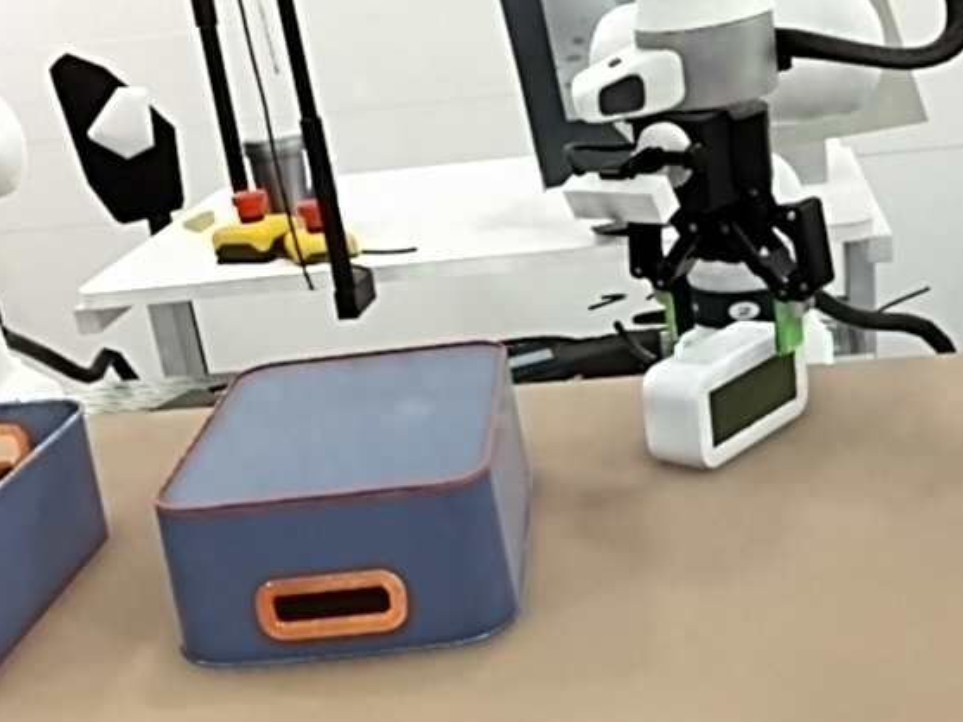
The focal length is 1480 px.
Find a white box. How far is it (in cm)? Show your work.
Pixel: (711, 392)
Edge pixels: (698, 343), (751, 443)
Size in the image = √((751 − 698)² + (443 − 343)²) = 113 px
True size ≈ 7.9 cm
Distance from the camera = focal length × true size ÷ size in the image = 1480 × 7.9 ÷ 113 = 103.5 cm
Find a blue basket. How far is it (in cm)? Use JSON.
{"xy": [303, 441], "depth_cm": 87.7}
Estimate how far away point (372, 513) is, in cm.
78.9
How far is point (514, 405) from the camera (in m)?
0.989
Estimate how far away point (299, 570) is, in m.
0.802
